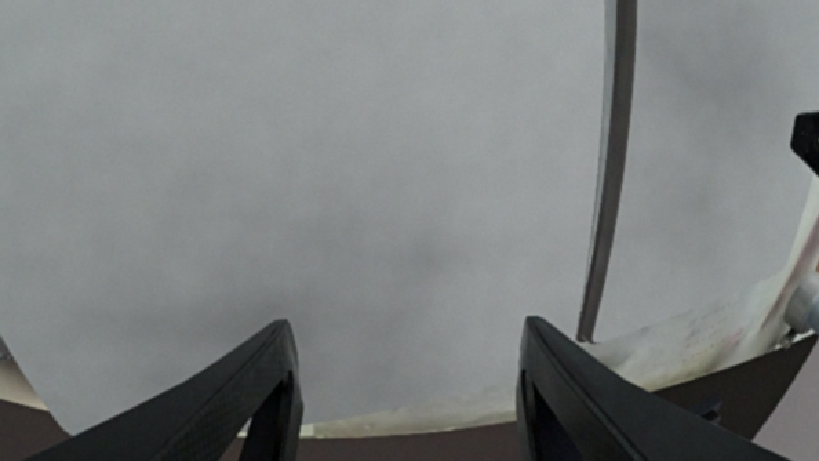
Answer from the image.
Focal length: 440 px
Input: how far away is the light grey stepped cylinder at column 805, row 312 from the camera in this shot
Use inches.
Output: 11.7
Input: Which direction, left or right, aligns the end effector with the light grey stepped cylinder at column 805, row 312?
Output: right
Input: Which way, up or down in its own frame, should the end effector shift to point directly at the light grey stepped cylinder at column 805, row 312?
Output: down
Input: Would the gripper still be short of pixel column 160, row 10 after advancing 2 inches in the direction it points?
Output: no
